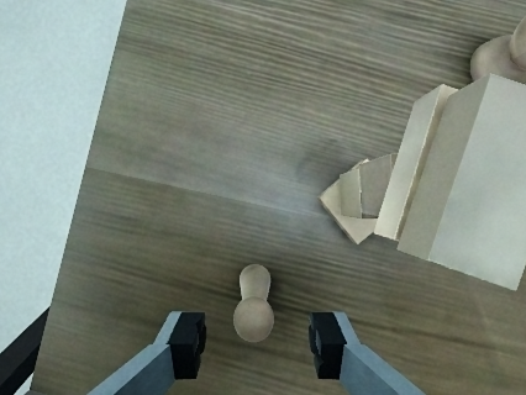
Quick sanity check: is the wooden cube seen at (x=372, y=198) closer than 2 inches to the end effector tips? no
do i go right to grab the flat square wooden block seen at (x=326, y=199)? yes
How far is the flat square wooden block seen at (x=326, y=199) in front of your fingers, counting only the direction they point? around 2.7 inches
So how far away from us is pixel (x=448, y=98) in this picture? around 3.0 inches
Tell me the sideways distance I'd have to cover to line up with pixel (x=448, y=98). 2.8 inches to the right
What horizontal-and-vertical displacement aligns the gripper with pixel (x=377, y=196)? 2.4 inches to the right / 2.1 inches up
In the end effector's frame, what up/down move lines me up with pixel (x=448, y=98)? 3.8 inches up
